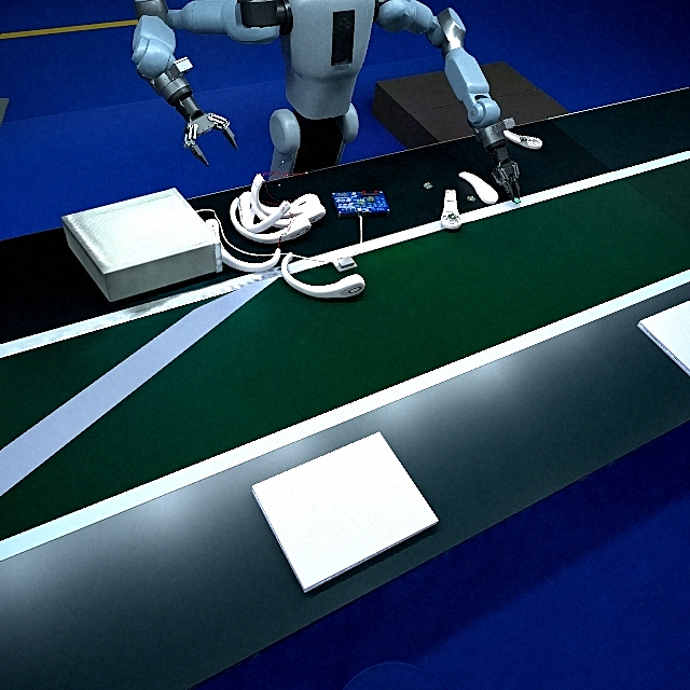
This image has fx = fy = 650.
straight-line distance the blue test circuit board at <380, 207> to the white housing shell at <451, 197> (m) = 0.25
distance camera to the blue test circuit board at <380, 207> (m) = 2.05
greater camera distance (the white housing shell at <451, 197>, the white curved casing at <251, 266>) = white housing shell
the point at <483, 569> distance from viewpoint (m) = 2.14
